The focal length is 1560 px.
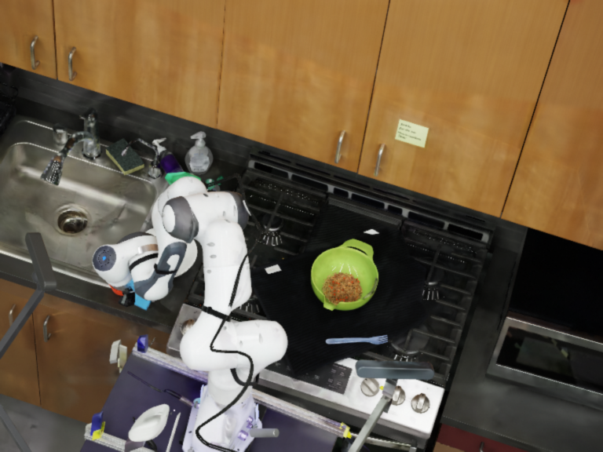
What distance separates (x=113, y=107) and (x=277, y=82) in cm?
92.9

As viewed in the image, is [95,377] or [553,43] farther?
[95,377]

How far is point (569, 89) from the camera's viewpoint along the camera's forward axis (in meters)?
3.615

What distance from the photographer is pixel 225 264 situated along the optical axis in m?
3.671

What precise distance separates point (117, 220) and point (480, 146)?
1329mm

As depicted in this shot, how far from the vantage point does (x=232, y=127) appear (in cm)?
411.6

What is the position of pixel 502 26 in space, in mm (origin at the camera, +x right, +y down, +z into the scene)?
(453, -452, 3533)

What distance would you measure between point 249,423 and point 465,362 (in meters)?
0.743

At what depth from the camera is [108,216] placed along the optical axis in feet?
15.501

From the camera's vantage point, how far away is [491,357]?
4.305m

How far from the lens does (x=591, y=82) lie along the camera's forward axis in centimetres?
357.8

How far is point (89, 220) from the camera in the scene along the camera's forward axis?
4712 mm

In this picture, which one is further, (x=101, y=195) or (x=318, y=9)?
(x=101, y=195)

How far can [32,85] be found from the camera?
4.741 m

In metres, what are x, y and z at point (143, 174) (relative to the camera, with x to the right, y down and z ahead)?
(-0.472, -0.154, 4.667)

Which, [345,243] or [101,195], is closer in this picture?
[345,243]

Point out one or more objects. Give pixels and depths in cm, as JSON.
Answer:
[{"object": "grate", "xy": [317, 195], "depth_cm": 454.5}, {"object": "cabinet door", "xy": [456, 151], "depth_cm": 390.6}, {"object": "light green bowl", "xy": [320, 267], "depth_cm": 435.1}]

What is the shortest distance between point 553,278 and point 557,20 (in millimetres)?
939
